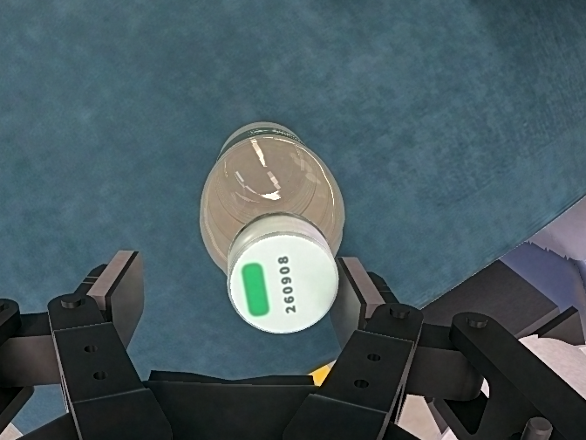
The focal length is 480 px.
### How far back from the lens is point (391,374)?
79 mm.

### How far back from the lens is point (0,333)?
90 mm.

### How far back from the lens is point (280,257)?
135 mm.

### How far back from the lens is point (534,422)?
72 mm.

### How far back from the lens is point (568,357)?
385 mm.

